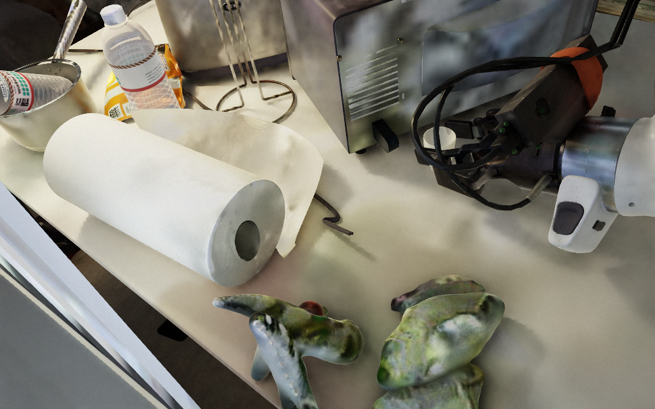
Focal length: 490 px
The width across the paper towel roll works out to 11.8 inches.
Relative to the camera, the power cord located at [327, 221] sits at a depth of 22.7 inches.
The distance separating the water bottle located at [144, 76] and the green cloth located at [433, 368] is roughly 19.9 inches.
The straight-line distance between the wire stand located at [249, 50] and the green toy dinosaur located at [283, 357] is 18.1 inches.
